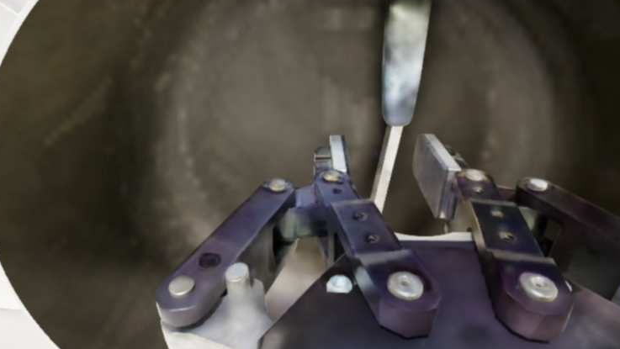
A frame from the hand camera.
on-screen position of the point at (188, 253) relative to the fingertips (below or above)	below
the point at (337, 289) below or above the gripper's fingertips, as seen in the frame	below
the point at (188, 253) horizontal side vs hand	left
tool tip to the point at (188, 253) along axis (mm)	21
